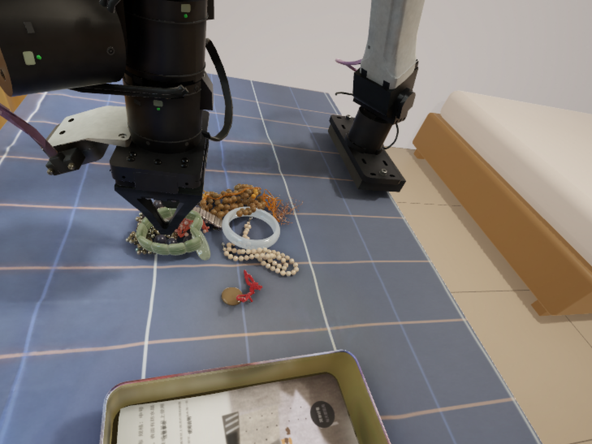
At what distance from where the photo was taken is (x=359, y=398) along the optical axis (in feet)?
0.979

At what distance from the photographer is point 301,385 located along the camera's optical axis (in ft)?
1.050

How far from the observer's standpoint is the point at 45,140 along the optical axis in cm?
23.8

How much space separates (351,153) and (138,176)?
0.404m

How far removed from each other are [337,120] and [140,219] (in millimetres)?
416

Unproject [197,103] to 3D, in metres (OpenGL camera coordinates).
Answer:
(-0.074, 0.089, -0.249)

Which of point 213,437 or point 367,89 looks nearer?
point 213,437

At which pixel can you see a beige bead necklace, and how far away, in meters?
[273,253], 0.417 meters

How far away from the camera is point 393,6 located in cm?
38.7

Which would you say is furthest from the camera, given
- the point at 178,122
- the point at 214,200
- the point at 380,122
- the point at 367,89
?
the point at 380,122

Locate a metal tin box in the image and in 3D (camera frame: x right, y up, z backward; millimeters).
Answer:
(368, 413), at (60, -162, -286)

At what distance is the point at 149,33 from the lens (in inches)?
7.83

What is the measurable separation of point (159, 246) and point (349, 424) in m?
0.259

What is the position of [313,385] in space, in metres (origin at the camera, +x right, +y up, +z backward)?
(0.016, -0.157, -0.322)

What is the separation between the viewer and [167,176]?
245 mm

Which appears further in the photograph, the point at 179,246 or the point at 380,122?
the point at 380,122

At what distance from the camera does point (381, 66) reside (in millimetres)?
460

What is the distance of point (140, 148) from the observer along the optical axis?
0.255m

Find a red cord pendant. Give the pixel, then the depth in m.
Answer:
(231, 297), 0.365 m

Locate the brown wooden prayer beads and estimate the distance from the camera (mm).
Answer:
[244,191], 467 mm

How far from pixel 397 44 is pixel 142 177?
352mm

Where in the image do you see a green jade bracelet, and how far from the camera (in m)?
(196, 229), 0.382 m
